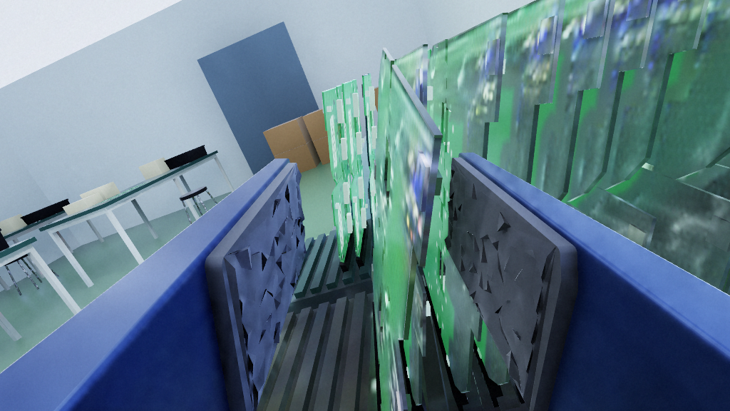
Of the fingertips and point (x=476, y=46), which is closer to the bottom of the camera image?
The fingertips
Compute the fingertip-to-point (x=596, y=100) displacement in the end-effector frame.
Right by 7.7 centimeters, then up by 2.4 centimeters, then forward by 3.9 centimeters
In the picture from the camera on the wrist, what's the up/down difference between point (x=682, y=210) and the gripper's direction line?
Down by 1.4 centimeters
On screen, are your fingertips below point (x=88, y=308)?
No
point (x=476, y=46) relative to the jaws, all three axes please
Right by 3.5 centimeters, then up by 4.1 centimeters, then forward by 4.1 centimeters
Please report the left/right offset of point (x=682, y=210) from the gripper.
Right by 11.3 centimeters
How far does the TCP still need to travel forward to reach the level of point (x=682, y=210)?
3.3 centimeters
